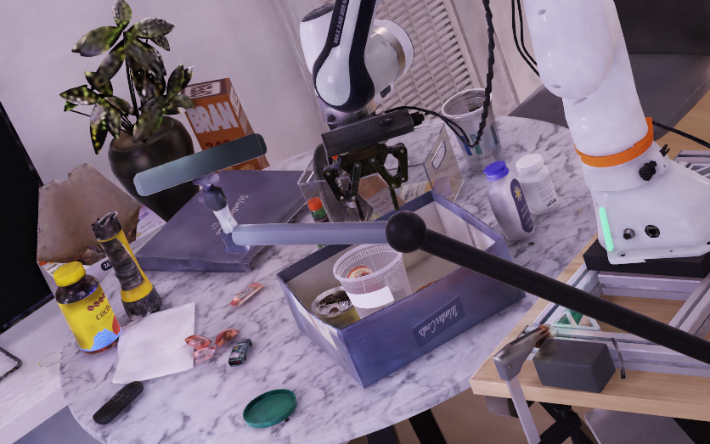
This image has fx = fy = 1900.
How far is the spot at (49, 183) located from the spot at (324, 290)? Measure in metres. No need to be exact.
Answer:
0.8 m
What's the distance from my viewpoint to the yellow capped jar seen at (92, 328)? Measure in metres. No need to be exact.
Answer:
3.4 m
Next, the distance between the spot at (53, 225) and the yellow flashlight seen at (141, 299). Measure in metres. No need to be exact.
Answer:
0.5 m
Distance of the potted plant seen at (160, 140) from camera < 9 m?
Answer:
yes
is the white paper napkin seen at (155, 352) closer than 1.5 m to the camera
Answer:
no
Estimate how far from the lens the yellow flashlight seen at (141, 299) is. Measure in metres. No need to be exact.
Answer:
3.4 m
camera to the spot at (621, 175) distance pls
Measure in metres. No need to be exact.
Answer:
2.8 m
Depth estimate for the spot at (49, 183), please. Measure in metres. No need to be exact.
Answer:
3.8 m
